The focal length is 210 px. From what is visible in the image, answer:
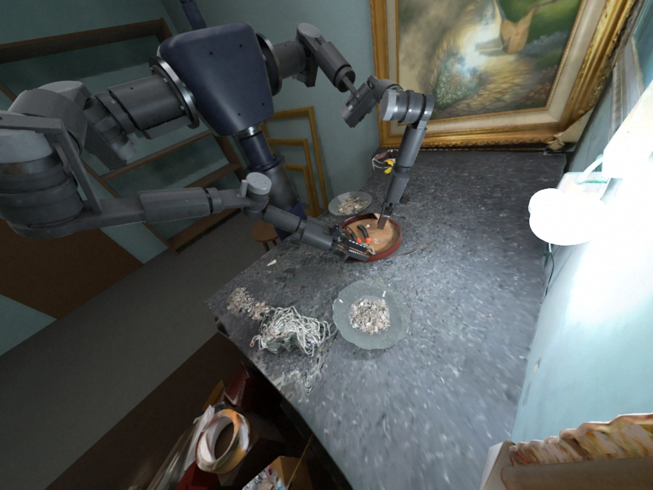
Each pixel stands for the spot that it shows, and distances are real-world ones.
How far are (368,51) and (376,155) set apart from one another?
1.734ft

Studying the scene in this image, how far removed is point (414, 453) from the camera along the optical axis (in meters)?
0.336

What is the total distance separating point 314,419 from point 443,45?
134.9 centimetres

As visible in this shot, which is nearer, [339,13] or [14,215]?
[14,215]

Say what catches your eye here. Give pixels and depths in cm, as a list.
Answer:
- tape roll (201,453): 42.7 cm
- white rounded fixture (585,219): 25.8 cm
- translucent plate (362,194): 91.0 cm
- tangled white cord (299,335): 48.8 cm

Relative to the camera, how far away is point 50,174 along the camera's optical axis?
261 millimetres

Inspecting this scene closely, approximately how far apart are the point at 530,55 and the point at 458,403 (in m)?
1.119

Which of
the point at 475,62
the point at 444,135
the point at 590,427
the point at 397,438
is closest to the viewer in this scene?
the point at 590,427

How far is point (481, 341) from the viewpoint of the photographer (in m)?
0.423

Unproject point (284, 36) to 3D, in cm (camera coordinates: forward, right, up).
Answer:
(136.0, -27.4, 136.4)

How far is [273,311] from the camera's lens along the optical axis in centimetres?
60.8

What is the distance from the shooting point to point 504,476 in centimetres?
17.1

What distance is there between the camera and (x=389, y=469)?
1.088 feet

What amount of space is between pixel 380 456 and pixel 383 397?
3.25 inches

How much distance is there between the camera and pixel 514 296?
1.540ft

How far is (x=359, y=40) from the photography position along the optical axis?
1094mm

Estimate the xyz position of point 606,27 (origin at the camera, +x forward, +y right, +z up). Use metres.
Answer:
(0.601, 0.810, 0.629)
